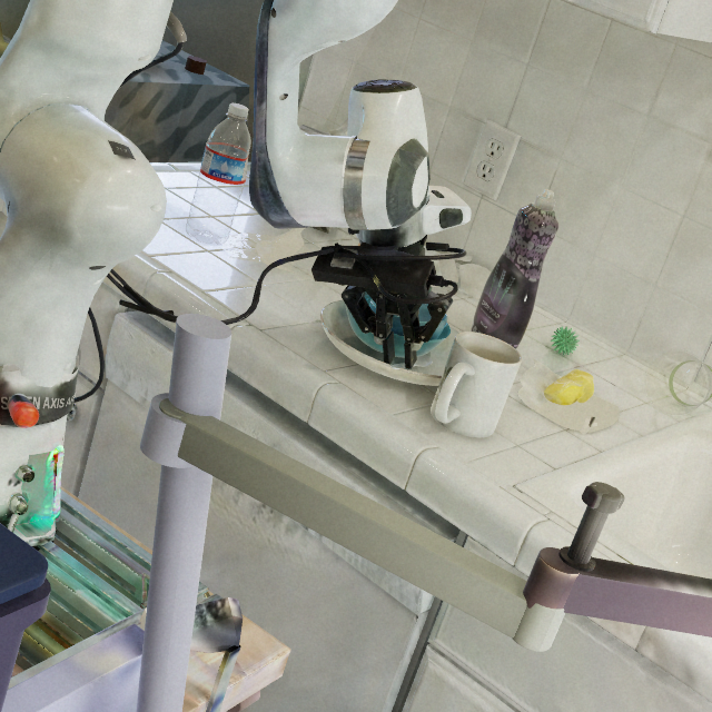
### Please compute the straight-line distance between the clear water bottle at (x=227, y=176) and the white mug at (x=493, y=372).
~0.54 metres.

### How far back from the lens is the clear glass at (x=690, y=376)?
~1.83 metres.

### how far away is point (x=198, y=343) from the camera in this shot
~0.73 metres.

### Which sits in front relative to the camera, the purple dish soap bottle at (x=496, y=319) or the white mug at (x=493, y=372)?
The white mug.

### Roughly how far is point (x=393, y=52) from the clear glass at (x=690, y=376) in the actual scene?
~0.75 metres.

